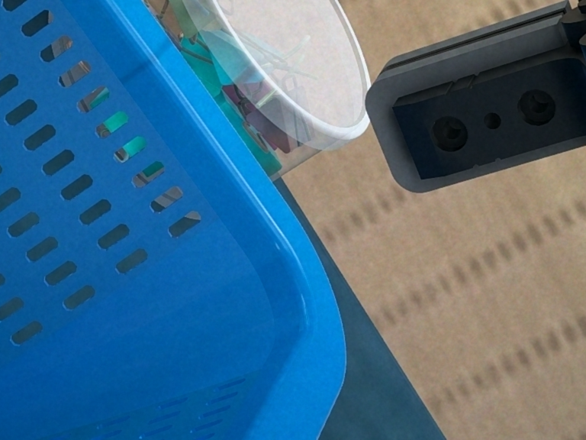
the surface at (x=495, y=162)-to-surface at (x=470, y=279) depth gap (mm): 975
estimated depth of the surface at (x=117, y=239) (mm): 688
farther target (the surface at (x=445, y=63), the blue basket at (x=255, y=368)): blue basket at (x=255, y=368)
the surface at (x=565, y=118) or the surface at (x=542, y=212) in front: surface at (x=565, y=118)
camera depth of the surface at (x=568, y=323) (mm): 1325
